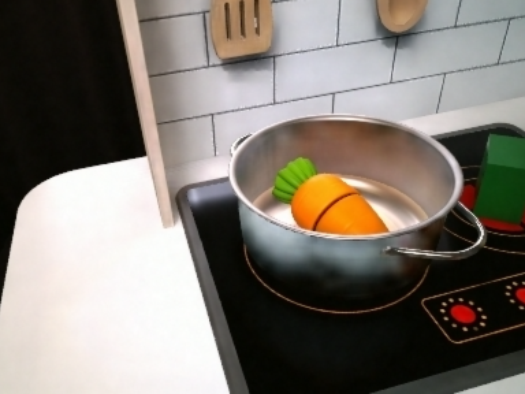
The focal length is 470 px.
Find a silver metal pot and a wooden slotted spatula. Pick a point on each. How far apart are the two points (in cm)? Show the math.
Silver metal pot: pixel (368, 264), depth ≈ 22.1 cm
Wooden slotted spatula: pixel (218, 29), depth ≈ 30.1 cm
Offset across the image ≈ 15.6 cm
Depth offset = 30.1 − 22.1 = 8.0 cm
Straight-line distance = √(offset across the image² + depth offset²) = √(15.6² + 8.0²) = 17.5 cm
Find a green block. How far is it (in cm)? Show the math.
Position in the image: (520, 162)
Edge pixels: (499, 221), (515, 136)
Size in the image = √((515 − 499)² + (221 − 136)²) = 86 px
True size ≈ 5.3 cm
Distance from the camera = focal length × true size / size in the image = 470 × 5.3 / 86 = 29.0 cm
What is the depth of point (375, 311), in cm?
24.0
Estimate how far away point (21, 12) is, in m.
0.96
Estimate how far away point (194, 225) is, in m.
0.31
